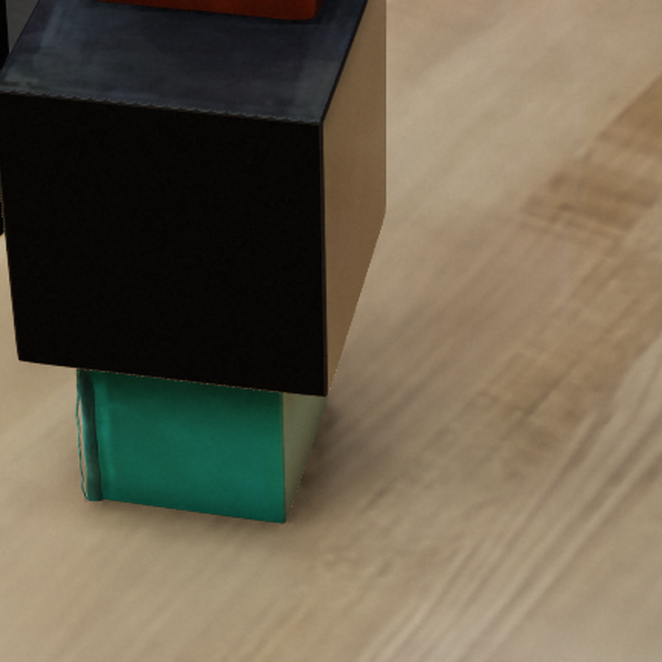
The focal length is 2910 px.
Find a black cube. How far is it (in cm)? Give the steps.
Location: (265, 204)
Opposite edges: (188, 11), (188, 381)
Apparent size = 381 - 11 = 370 px
Real size: about 7.6 cm
Distance from the camera = focal length * real size / apparent size = 2910 * 7.6 / 370 = 59.8 cm
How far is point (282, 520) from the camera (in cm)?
62.9
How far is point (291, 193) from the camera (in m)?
0.563
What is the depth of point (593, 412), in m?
0.657
